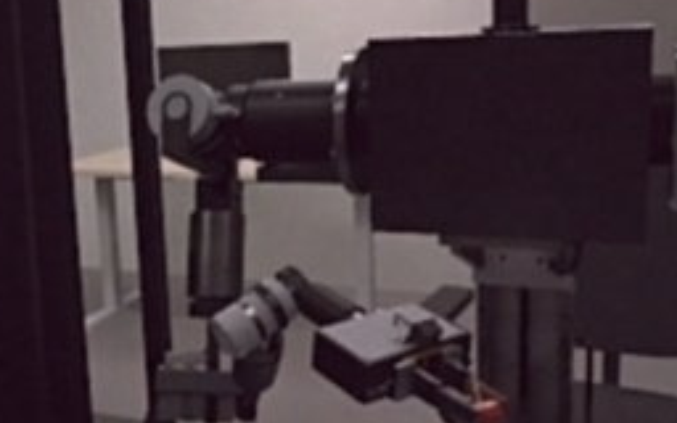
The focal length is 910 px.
Taking the spot at pixel [477, 64] as the closer one, how much farther is the spot at pixel [62, 101]? I need it in feet. No need to be exact. Don't use digits. Answer: Four feet
What is the distance between the camera and the spot at pixel [577, 149]? I need it in feet. No need to be exact. Don't use digits. Answer: Four feet
what is distance between the spot at pixel [477, 64] and the spot at pixel [62, 101]
I need it in feet. No need to be exact. Don't use digits. Answer: Five feet
I'd like to know which is nearer the camera: the spot at pixel [226, 141] or the spot at pixel [614, 141]. Answer: The spot at pixel [614, 141]
Please verify whether the lens is less than 3 feet from the spot at pixel [165, 382]. Reply YES or NO. Answer: NO
